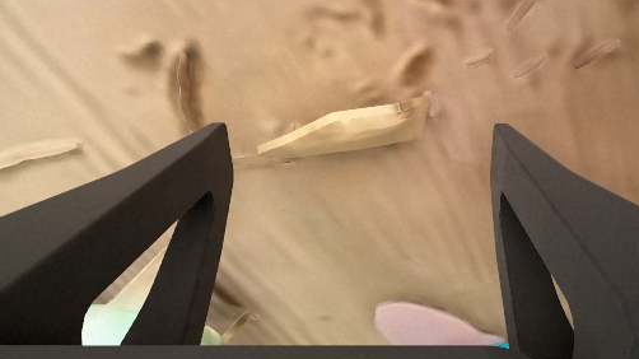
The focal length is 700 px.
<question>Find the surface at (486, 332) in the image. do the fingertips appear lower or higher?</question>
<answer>higher</answer>
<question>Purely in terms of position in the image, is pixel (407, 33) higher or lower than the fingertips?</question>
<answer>higher</answer>
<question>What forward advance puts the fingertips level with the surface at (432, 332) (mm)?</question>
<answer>29</answer>
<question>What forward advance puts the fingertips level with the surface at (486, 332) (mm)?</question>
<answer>29</answer>
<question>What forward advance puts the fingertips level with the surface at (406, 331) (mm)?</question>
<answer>29</answer>
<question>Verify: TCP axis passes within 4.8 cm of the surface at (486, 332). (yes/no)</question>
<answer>no</answer>
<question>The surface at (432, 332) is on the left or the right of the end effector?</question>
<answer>right</answer>
